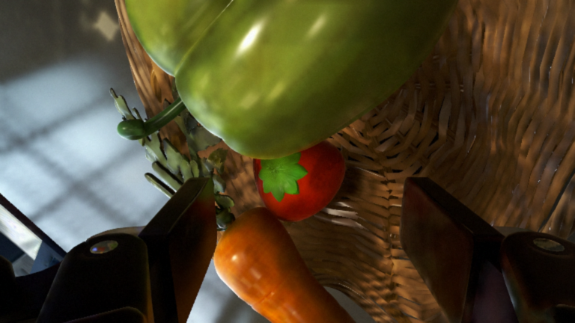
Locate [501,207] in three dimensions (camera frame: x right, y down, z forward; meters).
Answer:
(0.083, 0.018, 0.128)

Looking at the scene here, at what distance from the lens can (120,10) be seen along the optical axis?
119 millimetres

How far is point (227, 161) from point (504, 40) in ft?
0.43

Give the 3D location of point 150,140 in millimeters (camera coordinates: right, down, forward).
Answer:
(-57, -9, 139)

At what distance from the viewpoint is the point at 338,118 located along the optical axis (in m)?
0.09

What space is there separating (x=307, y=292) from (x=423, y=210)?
0.09 metres

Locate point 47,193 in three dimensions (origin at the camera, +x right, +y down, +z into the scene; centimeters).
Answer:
(-26.9, 3.6, 37.0)

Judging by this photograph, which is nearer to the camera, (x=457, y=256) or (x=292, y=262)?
(x=457, y=256)

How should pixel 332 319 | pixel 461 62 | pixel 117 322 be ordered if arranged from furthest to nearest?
pixel 332 319 → pixel 461 62 → pixel 117 322

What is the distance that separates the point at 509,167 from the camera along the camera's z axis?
122mm

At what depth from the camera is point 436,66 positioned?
5.21 inches

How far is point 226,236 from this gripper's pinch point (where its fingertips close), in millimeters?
62

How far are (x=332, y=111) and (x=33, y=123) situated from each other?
32.4cm

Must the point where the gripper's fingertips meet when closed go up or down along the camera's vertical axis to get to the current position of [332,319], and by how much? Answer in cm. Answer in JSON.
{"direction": "down", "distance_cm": 5.8}

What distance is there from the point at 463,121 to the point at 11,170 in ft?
1.49

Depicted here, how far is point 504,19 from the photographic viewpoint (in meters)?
0.11

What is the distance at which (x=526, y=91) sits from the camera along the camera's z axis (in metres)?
0.11

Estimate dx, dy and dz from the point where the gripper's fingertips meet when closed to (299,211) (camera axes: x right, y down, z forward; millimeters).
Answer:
(-1, 10, 49)

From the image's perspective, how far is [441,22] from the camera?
0.263 feet

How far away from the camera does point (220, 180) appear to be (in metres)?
0.14

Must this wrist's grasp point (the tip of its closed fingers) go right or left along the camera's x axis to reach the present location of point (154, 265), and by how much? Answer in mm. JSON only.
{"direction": "left", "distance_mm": 29}

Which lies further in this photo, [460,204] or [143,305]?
[460,204]

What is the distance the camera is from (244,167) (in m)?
0.18

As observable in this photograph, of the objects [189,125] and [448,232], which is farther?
[189,125]

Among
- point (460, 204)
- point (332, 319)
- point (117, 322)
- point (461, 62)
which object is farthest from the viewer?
point (332, 319)

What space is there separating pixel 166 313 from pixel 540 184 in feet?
0.37

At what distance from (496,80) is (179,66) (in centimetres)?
11.2
